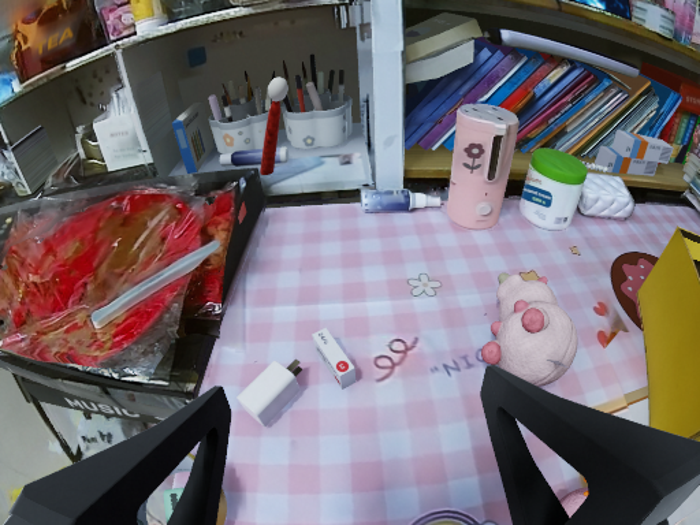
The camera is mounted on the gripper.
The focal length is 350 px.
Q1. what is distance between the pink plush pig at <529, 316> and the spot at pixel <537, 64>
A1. ~17.2 inches

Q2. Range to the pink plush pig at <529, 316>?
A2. The pink plush pig at <529, 316> sits about 9.9 inches away.

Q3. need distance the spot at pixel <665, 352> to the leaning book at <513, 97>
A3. roughly 17.3 inches

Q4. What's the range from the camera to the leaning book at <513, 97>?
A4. About 19.1 inches.

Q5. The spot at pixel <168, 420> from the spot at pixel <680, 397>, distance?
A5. 14.9 inches or so.

